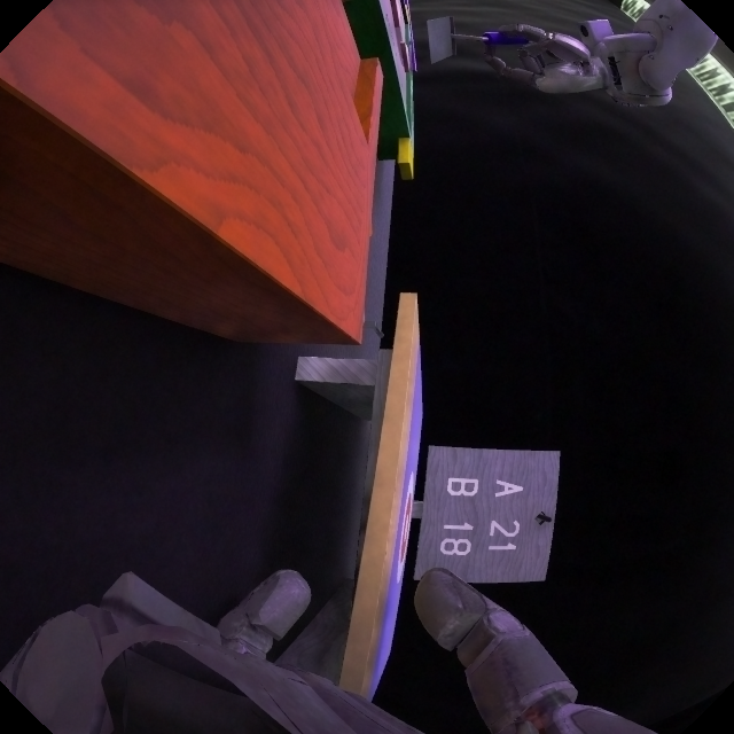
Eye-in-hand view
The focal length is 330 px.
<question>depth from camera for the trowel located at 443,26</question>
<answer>10.1 inches.</answer>
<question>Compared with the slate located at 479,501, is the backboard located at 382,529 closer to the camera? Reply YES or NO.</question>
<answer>YES.</answer>
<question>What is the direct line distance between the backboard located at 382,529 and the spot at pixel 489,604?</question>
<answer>1.6 inches.</answer>
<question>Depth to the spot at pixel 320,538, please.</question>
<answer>7.9 inches.</answer>
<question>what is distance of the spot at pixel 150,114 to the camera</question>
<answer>0.7 inches.</answer>
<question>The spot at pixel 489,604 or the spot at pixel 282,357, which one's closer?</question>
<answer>The spot at pixel 489,604.</answer>
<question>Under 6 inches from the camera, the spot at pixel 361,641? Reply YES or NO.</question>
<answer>YES.</answer>
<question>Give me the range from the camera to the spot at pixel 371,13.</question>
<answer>4.9 inches.</answer>
